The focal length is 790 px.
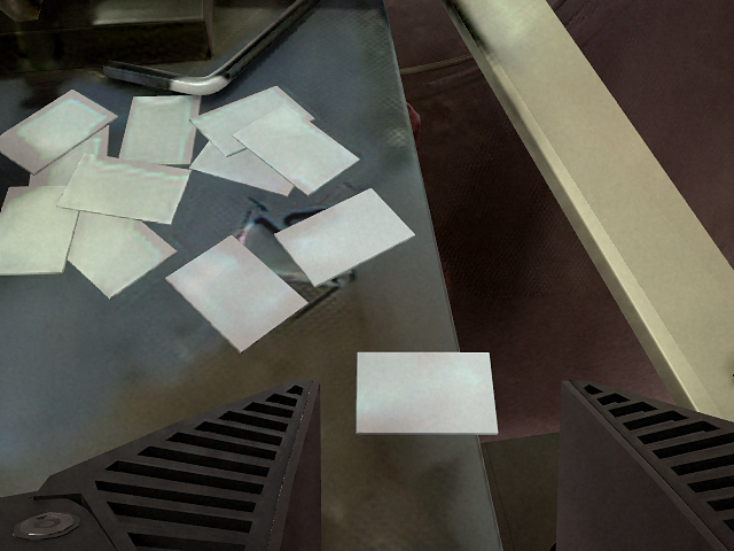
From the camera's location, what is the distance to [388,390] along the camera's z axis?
156 millimetres

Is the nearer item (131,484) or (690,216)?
(131,484)

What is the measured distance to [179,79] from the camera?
21.0 centimetres

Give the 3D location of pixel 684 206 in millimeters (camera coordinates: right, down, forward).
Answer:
(63, -14, 158)

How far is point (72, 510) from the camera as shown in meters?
0.075

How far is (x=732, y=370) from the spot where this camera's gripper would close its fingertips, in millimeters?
57

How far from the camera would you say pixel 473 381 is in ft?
0.515

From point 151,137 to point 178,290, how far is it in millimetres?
52

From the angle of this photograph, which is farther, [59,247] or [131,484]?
[59,247]

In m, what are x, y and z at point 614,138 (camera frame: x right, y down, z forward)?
(0.052, -0.029, 0.166)

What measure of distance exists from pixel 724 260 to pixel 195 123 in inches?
5.06

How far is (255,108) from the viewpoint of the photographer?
208mm

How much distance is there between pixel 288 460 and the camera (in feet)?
0.285

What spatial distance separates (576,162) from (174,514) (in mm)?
116

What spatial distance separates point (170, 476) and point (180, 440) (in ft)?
0.038

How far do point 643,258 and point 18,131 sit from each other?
15.4 centimetres

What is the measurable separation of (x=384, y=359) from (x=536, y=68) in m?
0.073

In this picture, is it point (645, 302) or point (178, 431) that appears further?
point (645, 302)

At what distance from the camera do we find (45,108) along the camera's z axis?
207mm

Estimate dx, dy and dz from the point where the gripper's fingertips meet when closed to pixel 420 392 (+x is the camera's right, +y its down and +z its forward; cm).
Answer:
(-0.1, -0.6, 3.5)

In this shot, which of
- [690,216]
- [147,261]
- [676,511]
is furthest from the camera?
[147,261]

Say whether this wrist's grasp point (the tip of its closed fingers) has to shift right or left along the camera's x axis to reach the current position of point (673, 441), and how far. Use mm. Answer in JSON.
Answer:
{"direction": "right", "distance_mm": 25}

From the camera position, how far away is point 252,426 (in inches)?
3.86

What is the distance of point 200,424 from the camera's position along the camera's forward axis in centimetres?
9.9

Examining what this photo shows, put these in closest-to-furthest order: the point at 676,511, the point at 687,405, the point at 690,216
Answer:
the point at 676,511, the point at 687,405, the point at 690,216

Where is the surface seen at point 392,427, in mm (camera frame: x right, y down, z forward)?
(5, 29, 151)

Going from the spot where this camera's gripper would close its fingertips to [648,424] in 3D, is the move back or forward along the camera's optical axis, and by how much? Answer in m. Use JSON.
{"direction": "back", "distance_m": 0.019}
